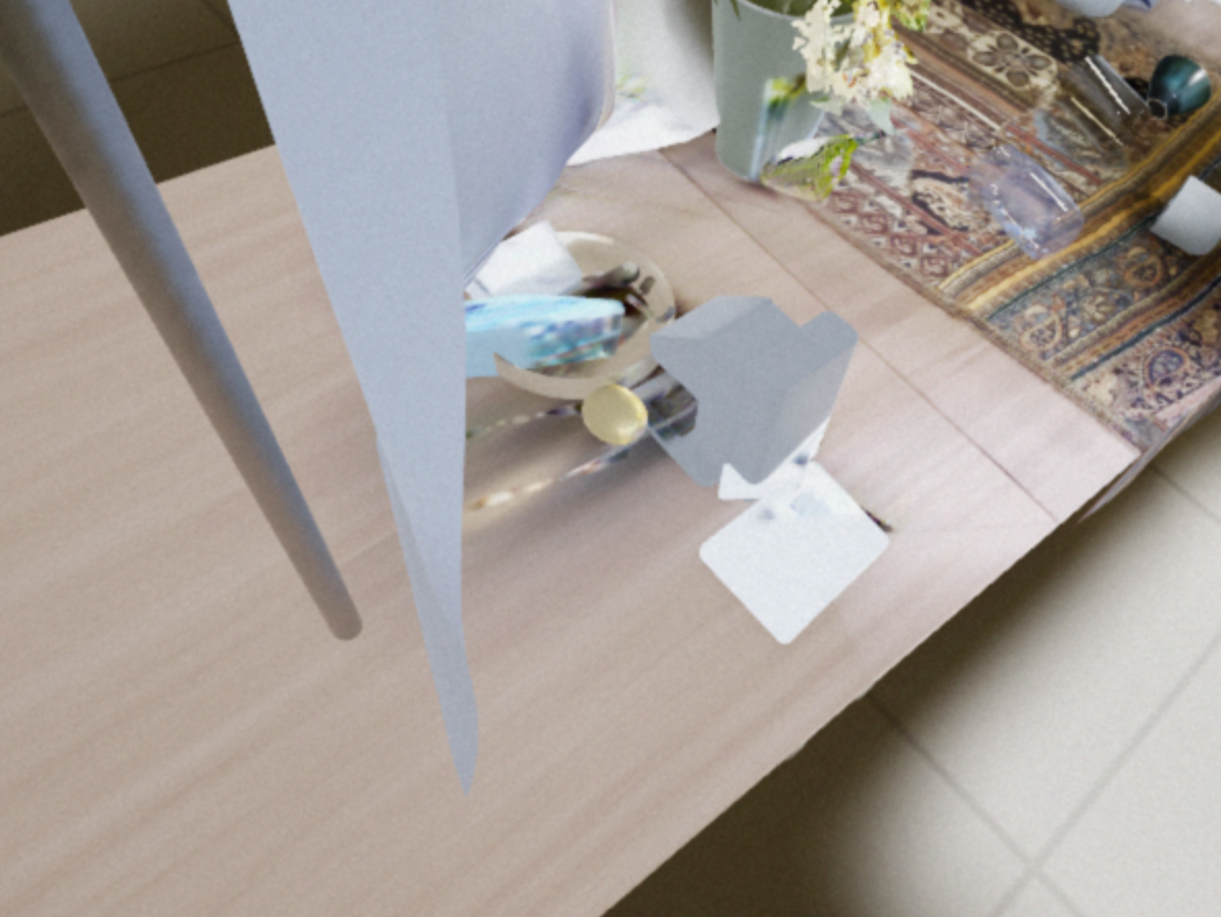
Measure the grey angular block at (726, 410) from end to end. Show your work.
Actual span ~ 16.9 cm
Edges: (699, 485), (769, 298)
Span in pixels = sqrt((769 - 699)**2 + (485 - 298)**2) = 200 px
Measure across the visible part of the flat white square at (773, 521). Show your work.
Actual span ~ 13.9 cm
Edges: (723, 468), (840, 592)
Span in pixels = sqrt((840 - 723)**2 + (592 - 468)**2) = 170 px
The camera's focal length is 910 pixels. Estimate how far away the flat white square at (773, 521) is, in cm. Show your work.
Depth = focal length * actual span / span in pixels = 910 * 13.9 / 170 = 74.4 cm
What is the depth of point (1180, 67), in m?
1.15
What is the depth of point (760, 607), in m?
0.72
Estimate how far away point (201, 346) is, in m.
0.36
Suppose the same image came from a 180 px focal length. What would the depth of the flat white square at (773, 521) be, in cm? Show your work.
Depth = focal length * actual span / span in pixels = 180 * 13.9 / 170 = 14.7 cm
